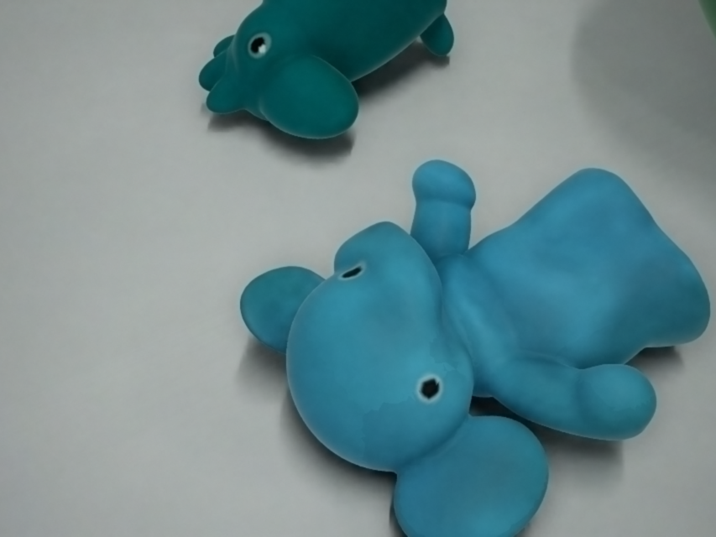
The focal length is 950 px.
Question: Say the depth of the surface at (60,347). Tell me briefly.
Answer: Its depth is about 9.0 in.

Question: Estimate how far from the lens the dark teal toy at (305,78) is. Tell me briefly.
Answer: Looks like 10.0 in.

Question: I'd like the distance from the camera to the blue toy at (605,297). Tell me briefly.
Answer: The camera is 7.4 in from the blue toy at (605,297).

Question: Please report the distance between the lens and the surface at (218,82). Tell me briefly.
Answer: Approximately 10.8 in.

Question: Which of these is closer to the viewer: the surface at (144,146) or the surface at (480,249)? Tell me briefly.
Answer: The surface at (480,249) is in front.

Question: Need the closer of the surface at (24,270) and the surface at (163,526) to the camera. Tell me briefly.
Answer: Should be the surface at (163,526).

